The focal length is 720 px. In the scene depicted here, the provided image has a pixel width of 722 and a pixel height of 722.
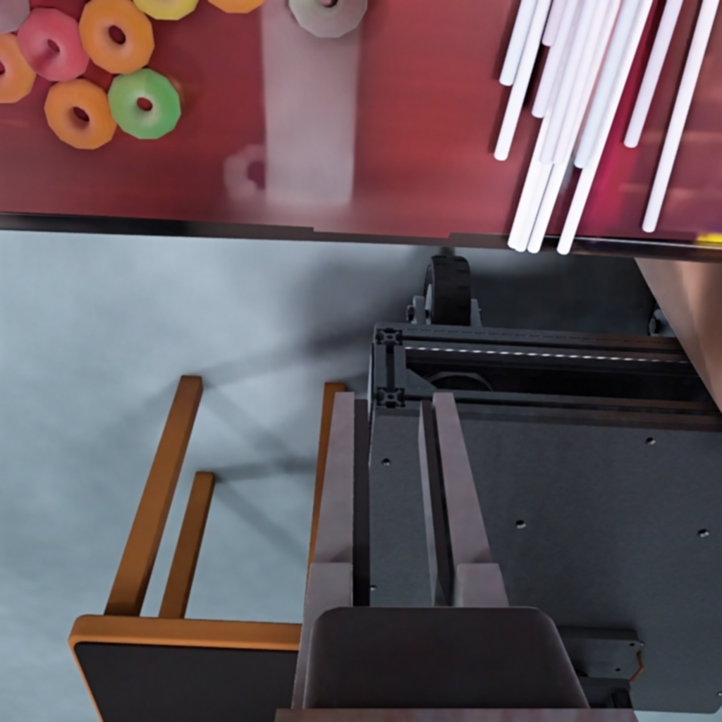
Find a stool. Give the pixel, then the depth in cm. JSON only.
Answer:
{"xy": [106, 654], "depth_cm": 75.6}

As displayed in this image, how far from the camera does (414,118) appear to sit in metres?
0.186

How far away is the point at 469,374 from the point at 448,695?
0.717 m

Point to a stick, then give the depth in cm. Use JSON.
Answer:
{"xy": [675, 127], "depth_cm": 18.2}

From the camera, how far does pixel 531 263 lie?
96.2 centimetres

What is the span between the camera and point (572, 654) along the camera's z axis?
862 millimetres

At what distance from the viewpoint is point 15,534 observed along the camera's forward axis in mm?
1368

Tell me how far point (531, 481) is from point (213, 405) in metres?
0.606

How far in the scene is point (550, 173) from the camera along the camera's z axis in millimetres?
195

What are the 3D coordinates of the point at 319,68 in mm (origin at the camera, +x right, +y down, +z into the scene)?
(-10, -73, 178)

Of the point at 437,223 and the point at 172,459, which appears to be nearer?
the point at 437,223

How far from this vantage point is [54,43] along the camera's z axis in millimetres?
176

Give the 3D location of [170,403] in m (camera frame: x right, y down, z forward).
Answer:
(-0.302, 0.068, 1.141)

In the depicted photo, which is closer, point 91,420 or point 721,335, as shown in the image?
point 721,335

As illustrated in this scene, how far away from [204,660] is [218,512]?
0.563 meters

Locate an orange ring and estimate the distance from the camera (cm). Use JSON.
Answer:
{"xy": [100, 19], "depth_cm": 16.5}

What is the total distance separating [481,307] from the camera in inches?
39.76

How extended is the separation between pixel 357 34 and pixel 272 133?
3.4 cm

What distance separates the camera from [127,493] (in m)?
1.285

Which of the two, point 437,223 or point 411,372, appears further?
point 411,372
